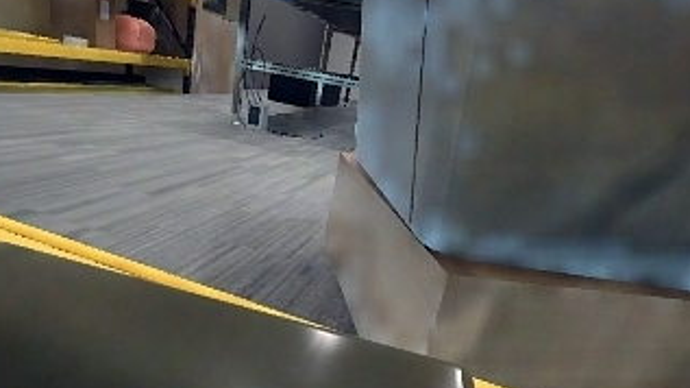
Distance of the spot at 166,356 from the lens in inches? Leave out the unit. 2.9
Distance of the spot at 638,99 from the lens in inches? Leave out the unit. 15.7
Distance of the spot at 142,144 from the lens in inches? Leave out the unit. 58.2
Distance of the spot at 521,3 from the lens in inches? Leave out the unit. 14.2
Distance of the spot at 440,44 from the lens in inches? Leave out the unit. 16.3
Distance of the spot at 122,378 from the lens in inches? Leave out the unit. 2.7
